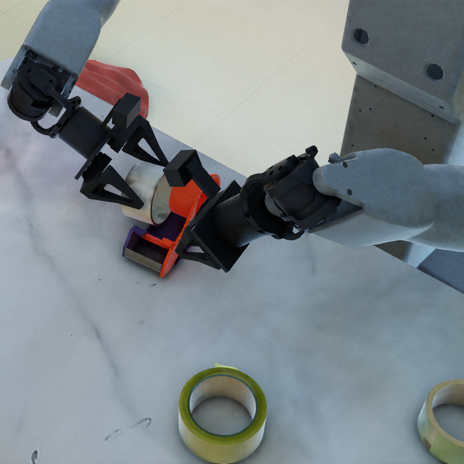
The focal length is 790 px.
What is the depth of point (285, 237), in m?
0.877
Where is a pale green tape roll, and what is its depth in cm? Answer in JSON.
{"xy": [441, 394], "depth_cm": 93.7}
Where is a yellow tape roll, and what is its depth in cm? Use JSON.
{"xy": [219, 446], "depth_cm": 88.7}
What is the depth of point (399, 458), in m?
0.915
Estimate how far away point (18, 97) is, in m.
1.103
